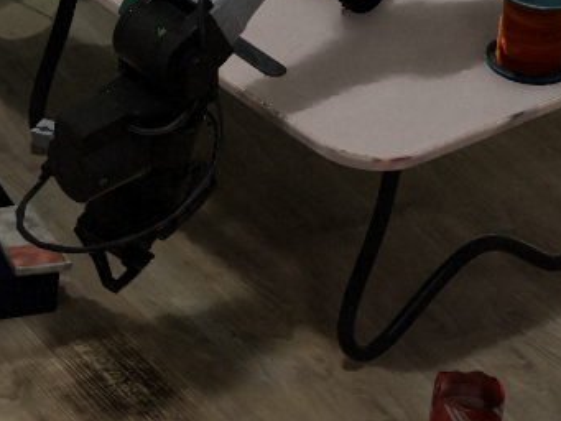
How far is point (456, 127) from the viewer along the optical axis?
3.242 m

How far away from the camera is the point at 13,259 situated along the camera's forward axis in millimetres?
3385

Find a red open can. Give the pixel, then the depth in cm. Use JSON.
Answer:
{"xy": [481, 410], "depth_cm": 319.4}

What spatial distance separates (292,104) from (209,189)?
99mm

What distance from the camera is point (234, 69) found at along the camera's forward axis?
10.775ft

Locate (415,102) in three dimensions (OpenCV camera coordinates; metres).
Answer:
(0.112, -0.090, 3.269)

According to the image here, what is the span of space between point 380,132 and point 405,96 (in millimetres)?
64

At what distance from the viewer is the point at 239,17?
3087 mm

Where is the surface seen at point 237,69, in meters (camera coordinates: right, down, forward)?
(-0.036, -0.117, 3.285)

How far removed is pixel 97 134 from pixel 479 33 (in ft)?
1.485

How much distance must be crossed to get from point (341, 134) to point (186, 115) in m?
0.187

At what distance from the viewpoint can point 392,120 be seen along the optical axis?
3.241 meters

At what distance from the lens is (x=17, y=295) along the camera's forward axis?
3393 millimetres

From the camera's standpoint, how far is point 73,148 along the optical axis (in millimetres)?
3068

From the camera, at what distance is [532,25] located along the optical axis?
10.789 ft
